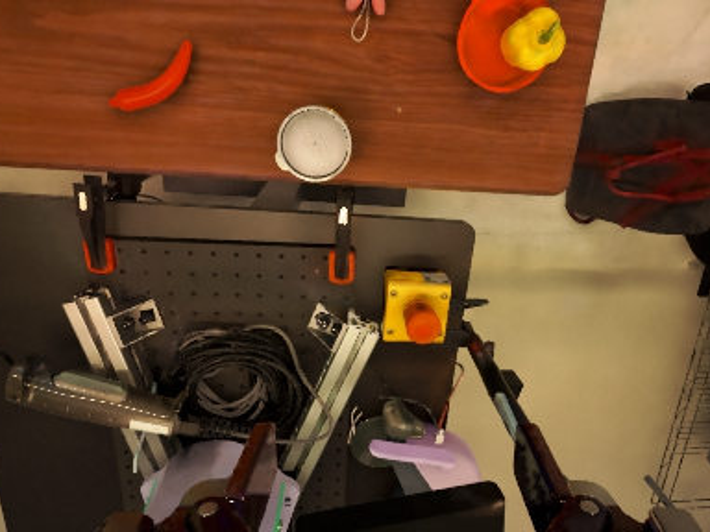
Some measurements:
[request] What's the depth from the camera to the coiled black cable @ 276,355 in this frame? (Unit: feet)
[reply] ~1.9 feet
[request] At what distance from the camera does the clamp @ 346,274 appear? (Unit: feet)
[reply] ~1.8 feet
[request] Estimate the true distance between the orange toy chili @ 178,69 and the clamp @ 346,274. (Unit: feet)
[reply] ~0.9 feet
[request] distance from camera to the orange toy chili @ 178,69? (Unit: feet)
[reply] ~1.4 feet
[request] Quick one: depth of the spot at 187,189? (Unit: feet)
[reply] ~4.0 feet
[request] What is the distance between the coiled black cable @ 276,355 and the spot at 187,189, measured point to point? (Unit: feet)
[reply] ~2.5 feet
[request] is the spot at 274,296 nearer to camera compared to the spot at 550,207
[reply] yes
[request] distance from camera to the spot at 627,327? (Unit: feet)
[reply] ~4.6 feet
